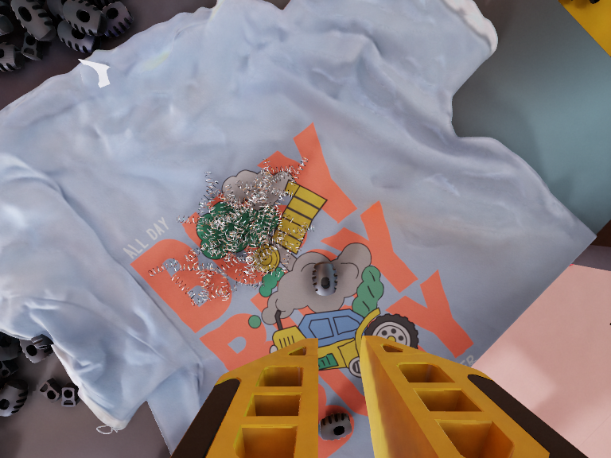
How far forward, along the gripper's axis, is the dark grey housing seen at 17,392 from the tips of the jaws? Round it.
I'd say 5 cm.
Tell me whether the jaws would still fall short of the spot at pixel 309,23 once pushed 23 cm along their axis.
no
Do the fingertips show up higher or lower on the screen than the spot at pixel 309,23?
In the photo, the fingertips appear lower than the spot at pixel 309,23.
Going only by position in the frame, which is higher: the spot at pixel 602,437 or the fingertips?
The fingertips are higher in the frame.
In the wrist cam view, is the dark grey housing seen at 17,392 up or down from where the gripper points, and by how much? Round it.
I'd say 9 cm down.
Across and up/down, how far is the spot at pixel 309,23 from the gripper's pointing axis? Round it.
Go 1 cm left and 12 cm up.
